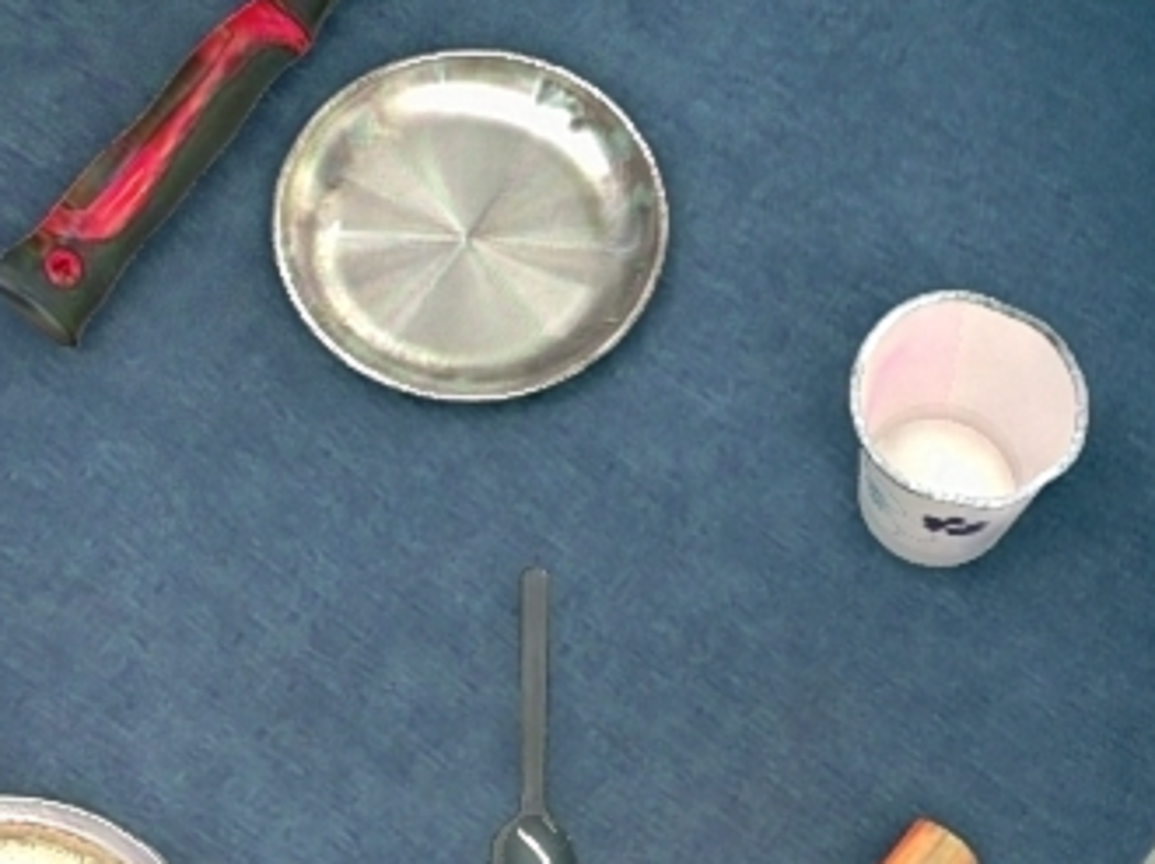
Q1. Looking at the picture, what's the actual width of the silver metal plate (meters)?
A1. 0.14

